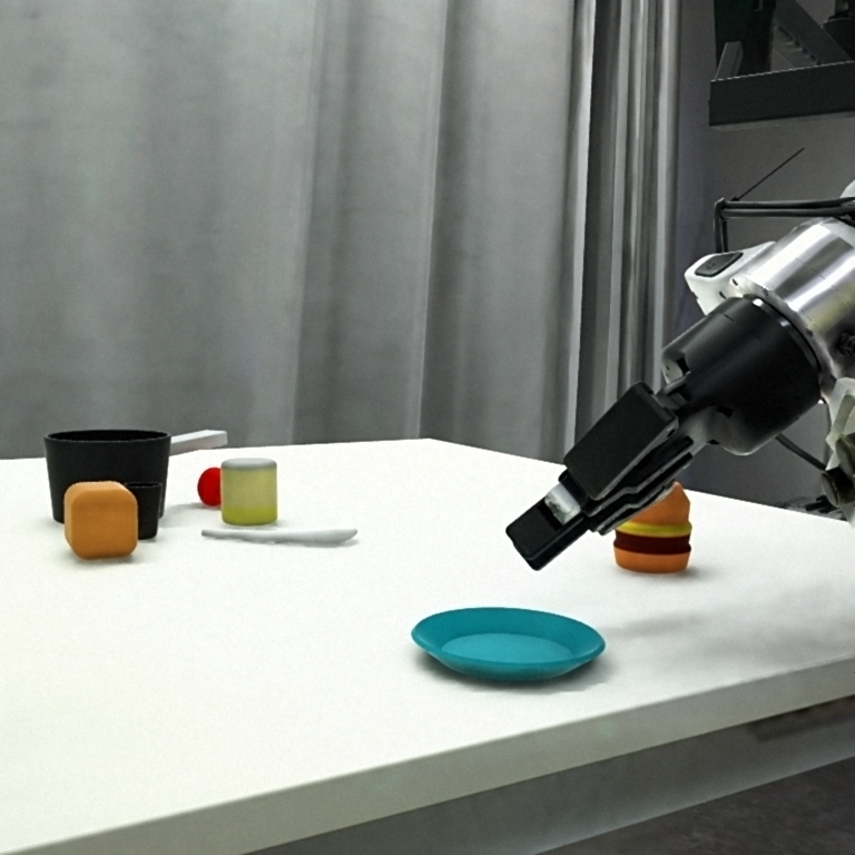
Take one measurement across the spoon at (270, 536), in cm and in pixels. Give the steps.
Physical size: about 11.1 cm
Edge pixels: (210, 537), (354, 535)
Size in pixels = sqrt((354 - 210)^2 + (537 - 535)^2) = 144 px
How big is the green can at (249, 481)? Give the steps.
Physical size: about 5.7 cm
Edge pixels: (249, 457), (249, 526)
Size in pixels = 526 - 457 = 69 px
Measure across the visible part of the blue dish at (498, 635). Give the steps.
Physical size: about 9.3 cm
Edge pixels: (416, 643), (605, 643)
Size in pixels = 605 - 416 = 189 px
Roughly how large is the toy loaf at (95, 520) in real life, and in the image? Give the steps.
Physical size: about 5.3 cm
Edge pixels: (64, 520), (137, 520)
Size in pixels = 137 - 64 = 73 px
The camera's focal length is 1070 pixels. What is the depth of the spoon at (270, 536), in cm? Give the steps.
Depth = focal length * physical size / size in pixels = 1070 * 11.1 / 144 = 82.5 cm
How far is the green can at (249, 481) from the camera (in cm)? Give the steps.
Depth = focal length * physical size / size in pixels = 1070 * 5.7 / 69 = 88.4 cm
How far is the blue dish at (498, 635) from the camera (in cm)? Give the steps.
Depth = focal length * physical size / size in pixels = 1070 * 9.3 / 189 = 52.7 cm
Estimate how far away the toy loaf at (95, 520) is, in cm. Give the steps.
Depth = focal length * physical size / size in pixels = 1070 * 5.3 / 73 = 77.7 cm
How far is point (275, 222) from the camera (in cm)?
206.0
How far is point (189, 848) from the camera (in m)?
0.370
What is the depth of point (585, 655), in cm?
50.7
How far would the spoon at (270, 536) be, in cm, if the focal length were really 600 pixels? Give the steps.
Depth = focal length * physical size / size in pixels = 600 * 11.1 / 144 = 46.2 cm
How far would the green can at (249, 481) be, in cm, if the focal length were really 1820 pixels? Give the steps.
Depth = focal length * physical size / size in pixels = 1820 * 5.7 / 69 = 150.3 cm
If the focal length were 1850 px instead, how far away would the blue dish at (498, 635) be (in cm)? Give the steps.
Depth = focal length * physical size / size in pixels = 1850 * 9.3 / 189 = 91.0 cm
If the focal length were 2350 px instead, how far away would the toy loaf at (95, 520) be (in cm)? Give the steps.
Depth = focal length * physical size / size in pixels = 2350 * 5.3 / 73 = 170.6 cm
